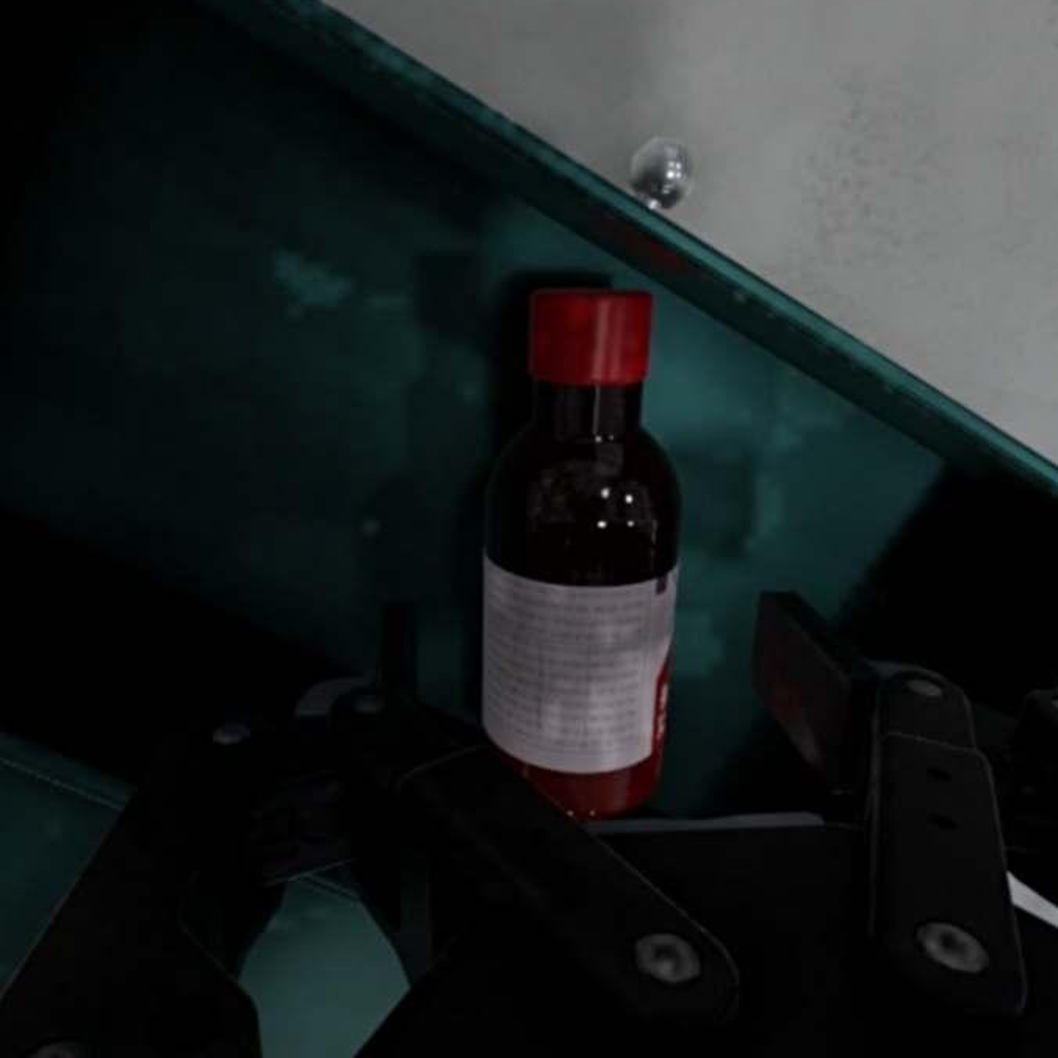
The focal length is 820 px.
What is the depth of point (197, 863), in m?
0.087
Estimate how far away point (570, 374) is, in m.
0.164
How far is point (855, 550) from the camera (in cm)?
21.5
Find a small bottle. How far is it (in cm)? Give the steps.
Location: (589, 625)
Endpoints: (483, 596), (674, 602)
Size in the image = √((674 − 483)² + (602 − 596)²) = 191 px
Physical size ≈ 4.2 cm
Distance from the camera = focal length × physical size ÷ size in the image = 820 × 4.2 ÷ 191 = 18.0 cm
